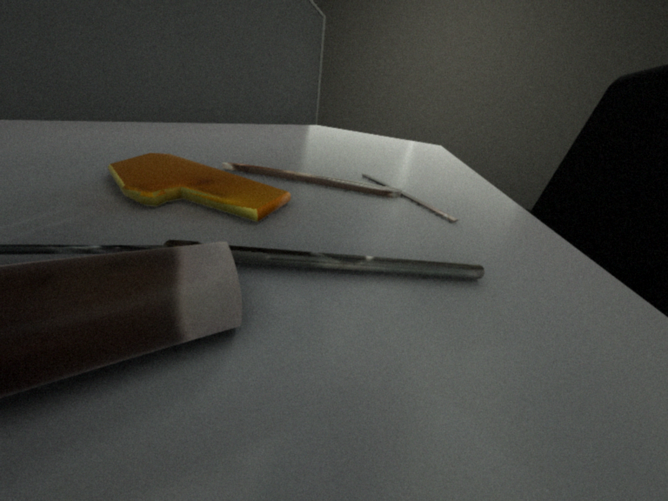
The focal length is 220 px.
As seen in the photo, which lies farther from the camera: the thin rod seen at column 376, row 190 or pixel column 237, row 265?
The thin rod seen at column 376, row 190

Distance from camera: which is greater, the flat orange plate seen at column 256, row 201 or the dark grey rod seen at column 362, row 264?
The flat orange plate

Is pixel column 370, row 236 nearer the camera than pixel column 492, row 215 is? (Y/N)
Y

